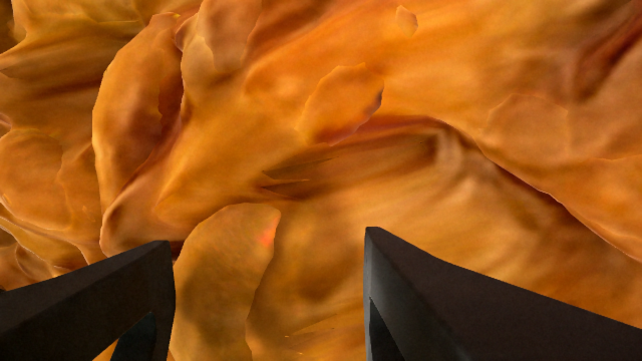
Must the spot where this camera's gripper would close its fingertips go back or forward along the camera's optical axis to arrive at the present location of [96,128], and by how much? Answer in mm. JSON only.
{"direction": "forward", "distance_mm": 21}

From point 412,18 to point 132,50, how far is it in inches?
2.42

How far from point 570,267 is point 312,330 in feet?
0.175

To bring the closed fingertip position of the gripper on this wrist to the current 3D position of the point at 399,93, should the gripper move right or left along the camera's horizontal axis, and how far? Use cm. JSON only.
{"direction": "right", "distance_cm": 2.4}

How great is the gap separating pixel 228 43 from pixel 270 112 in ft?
0.059

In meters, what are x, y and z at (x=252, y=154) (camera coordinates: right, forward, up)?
(-0.013, 0.122, 0.005)

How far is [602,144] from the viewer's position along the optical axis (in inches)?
4.41

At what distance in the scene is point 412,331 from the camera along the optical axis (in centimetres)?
7.0

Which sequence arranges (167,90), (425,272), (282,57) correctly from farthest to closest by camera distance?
(167,90) → (282,57) → (425,272)

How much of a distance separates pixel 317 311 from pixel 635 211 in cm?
6.0

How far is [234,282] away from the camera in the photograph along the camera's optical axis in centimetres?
12.6

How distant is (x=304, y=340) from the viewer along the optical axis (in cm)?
12.8

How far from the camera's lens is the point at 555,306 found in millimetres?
62

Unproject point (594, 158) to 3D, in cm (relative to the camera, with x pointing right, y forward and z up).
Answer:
(4.6, 11.3, 0.4)

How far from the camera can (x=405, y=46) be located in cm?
11.7

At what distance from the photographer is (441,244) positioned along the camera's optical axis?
0.134m

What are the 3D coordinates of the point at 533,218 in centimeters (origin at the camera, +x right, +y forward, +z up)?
(4.4, 13.7, -0.8)

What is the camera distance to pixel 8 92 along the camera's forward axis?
156mm

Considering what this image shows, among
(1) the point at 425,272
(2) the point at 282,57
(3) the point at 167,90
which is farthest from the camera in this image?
(3) the point at 167,90

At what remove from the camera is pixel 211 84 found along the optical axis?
128mm

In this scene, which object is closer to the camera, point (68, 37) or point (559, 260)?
point (559, 260)

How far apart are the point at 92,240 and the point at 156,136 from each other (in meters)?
0.036

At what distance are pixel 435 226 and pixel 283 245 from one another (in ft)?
0.102

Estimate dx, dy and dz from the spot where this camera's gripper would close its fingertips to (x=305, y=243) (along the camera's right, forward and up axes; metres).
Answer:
(0.007, 0.005, 0.004)

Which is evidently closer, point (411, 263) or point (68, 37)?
point (411, 263)

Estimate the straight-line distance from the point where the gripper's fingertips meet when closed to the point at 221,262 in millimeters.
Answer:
10

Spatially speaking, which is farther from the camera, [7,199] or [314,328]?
[7,199]
